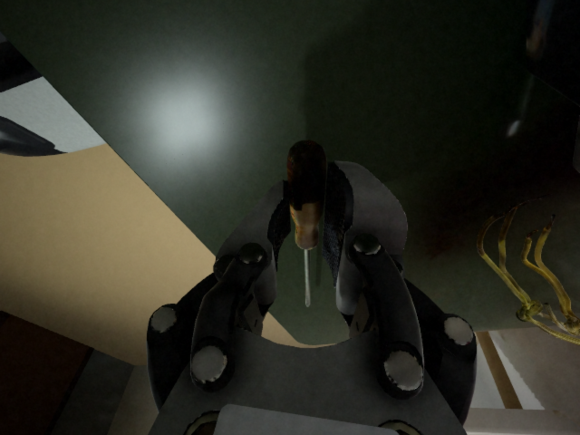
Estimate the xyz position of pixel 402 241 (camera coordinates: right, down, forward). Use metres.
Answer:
(0.037, 0.008, 0.089)

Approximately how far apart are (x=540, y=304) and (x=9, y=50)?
36.04 inches

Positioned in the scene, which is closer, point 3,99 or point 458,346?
point 458,346

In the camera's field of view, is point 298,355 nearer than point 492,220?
Yes

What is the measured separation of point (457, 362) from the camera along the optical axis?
0.228 ft

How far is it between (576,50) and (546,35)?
1.4cm

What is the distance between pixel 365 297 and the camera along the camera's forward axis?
0.074m

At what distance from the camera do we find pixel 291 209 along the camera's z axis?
0.137 m

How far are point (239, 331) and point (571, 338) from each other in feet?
1.049

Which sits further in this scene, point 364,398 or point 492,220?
point 492,220

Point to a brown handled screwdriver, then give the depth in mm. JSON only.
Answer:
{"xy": [304, 191], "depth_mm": 120}

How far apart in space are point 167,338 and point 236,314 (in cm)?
2.5

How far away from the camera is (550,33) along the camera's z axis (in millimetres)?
85

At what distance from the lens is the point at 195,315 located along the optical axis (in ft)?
0.286

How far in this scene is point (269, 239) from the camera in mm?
99

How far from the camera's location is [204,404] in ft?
0.198

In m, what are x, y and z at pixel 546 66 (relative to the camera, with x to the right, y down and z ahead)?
(0.088, -0.052, 0.092)

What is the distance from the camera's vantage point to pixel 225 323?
0.065 meters
